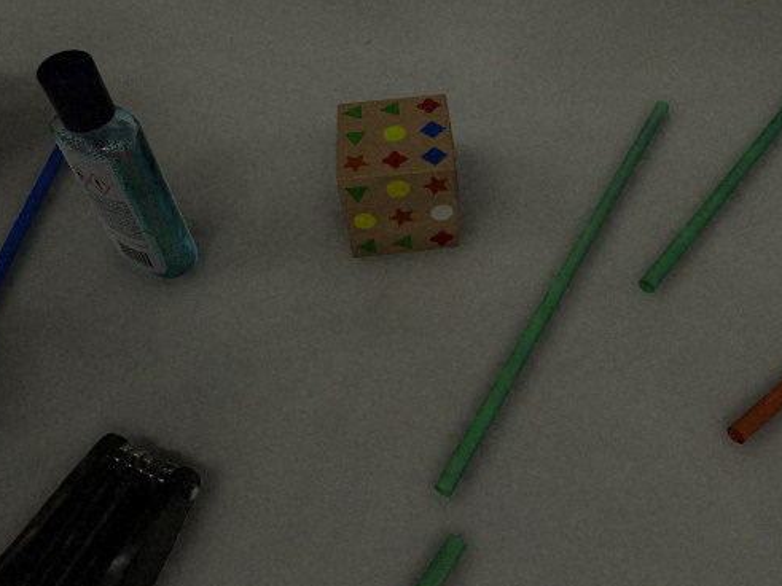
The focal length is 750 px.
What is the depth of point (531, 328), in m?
0.330
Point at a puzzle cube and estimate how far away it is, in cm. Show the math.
Position in the image: (416, 214)
Edge pixels: (388, 98), (405, 252)
Apparent span = √((405 − 388)² + (252 − 98)²) = 155 px
Actual span ≈ 7.5 cm
Depth = focal length × actual span / apparent span = 750 × 7.5 / 155 = 36.3 cm
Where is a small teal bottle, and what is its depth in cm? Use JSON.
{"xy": [120, 180], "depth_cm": 32.3}
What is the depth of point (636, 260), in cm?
35.7
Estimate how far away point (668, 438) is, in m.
0.300
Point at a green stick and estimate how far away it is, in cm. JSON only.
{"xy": [655, 273], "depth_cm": 34.2}
